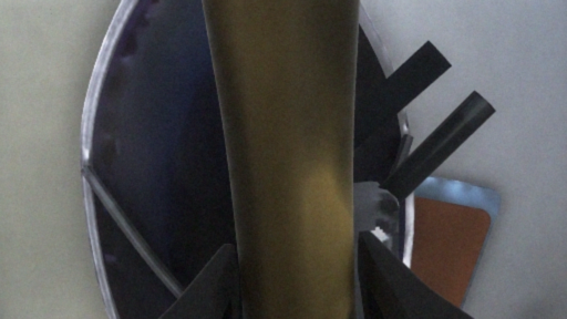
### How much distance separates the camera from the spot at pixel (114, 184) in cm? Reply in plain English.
Maybe 18.1 centimetres.

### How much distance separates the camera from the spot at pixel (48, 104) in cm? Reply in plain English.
Maybe 21.7 centimetres.

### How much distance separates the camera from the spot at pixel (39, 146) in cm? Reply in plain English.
Maybe 22.2 centimetres.

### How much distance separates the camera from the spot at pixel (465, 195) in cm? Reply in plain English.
Maybe 25.1 centimetres.

